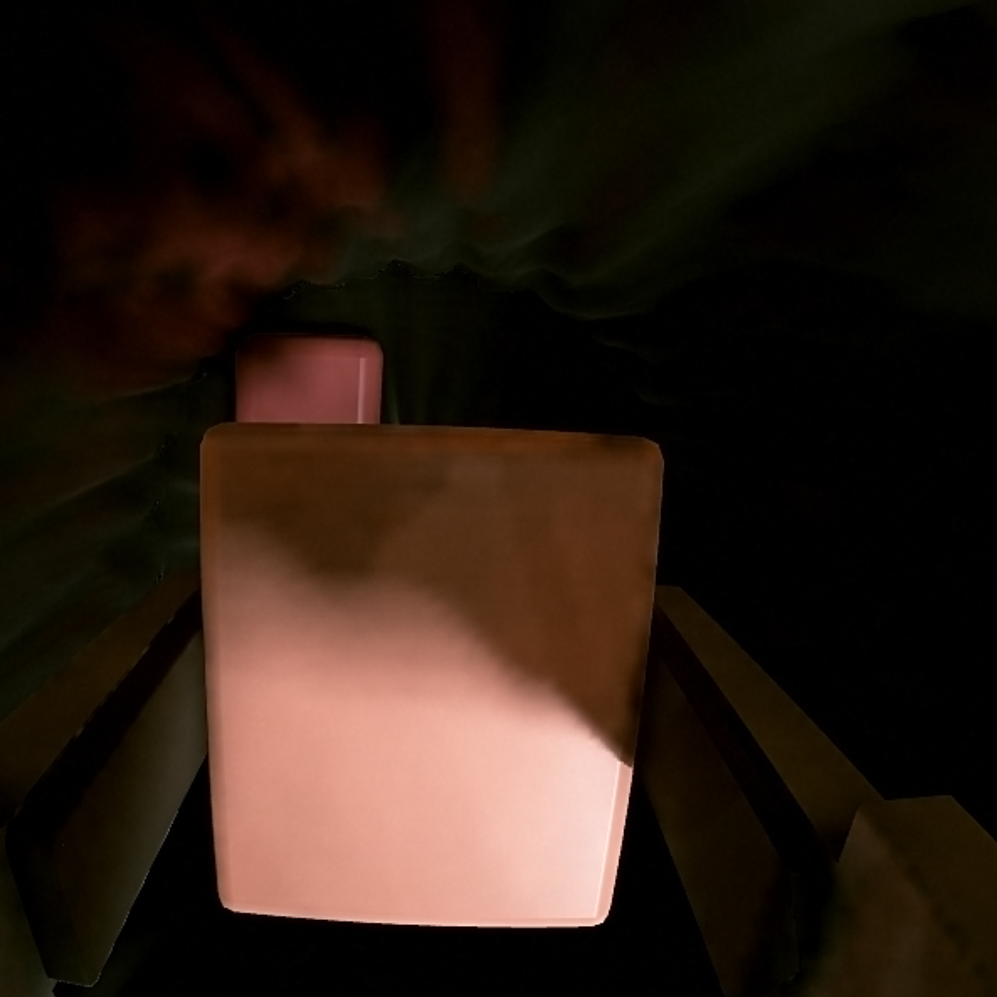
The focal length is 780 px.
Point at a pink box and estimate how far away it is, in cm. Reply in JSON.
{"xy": [390, 673], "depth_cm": 6.6}
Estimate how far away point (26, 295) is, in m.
0.120
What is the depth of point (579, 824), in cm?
6.8
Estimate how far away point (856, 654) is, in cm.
15.4
